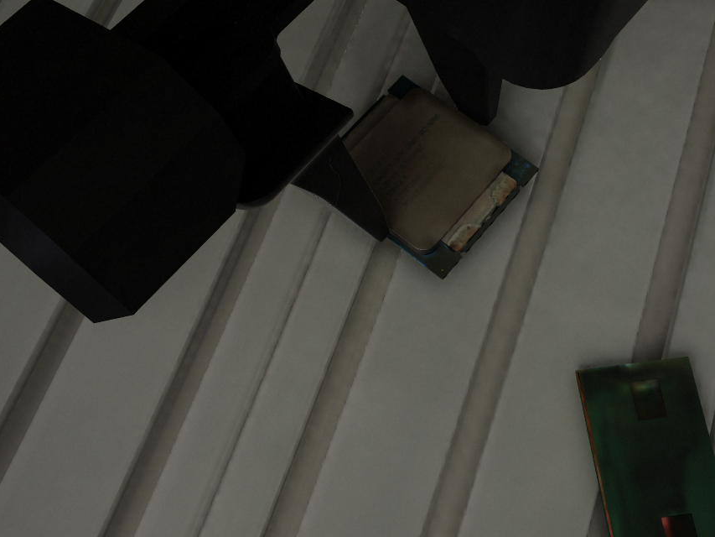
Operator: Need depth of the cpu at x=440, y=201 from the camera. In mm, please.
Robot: Approx. 231 mm.
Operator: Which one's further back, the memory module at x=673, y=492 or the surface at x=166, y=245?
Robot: The memory module at x=673, y=492.
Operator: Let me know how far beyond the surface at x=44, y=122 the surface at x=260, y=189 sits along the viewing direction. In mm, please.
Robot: Approx. 21 mm.
